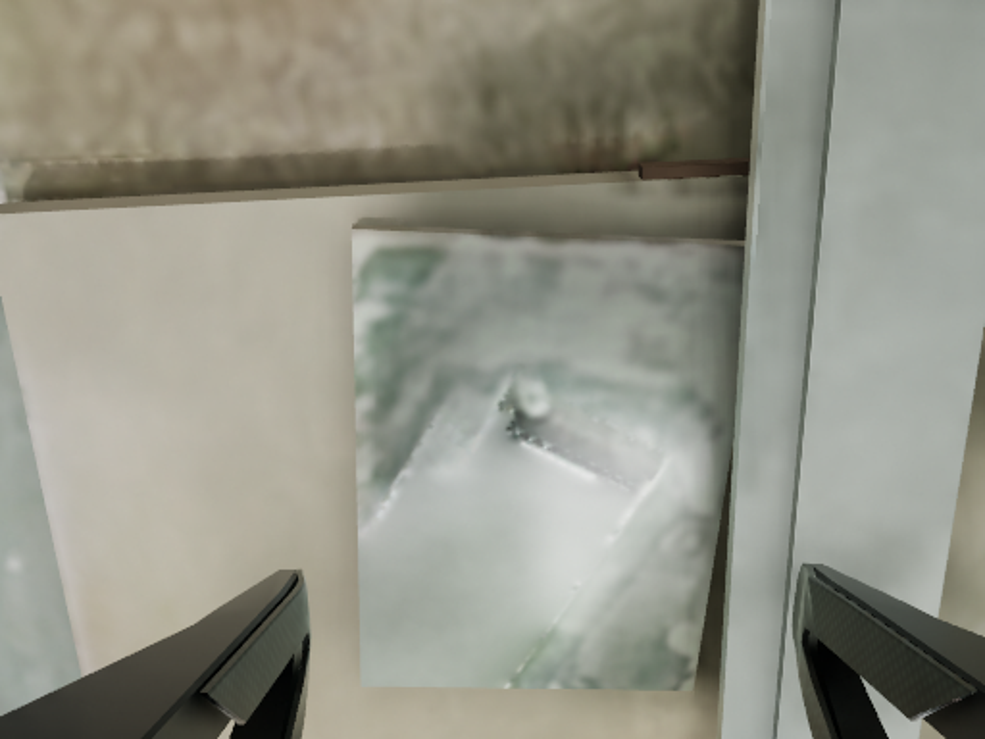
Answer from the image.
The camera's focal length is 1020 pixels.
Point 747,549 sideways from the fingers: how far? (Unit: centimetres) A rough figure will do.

I'd say 4 centimetres to the right.

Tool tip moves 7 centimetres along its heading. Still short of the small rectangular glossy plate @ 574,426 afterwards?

no

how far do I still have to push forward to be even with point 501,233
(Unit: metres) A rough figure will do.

Something like 0.04 metres.

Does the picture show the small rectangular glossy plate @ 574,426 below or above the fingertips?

The small rectangular glossy plate @ 574,426 appears above the fingertips in the picture.

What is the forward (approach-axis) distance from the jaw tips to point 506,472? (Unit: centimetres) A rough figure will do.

3 centimetres.

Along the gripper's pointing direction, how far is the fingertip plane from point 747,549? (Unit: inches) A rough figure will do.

Point 747,549 is 1 inch ahead.

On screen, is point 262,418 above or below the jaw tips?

In the picture, point 262,418 is above the jaw tips.

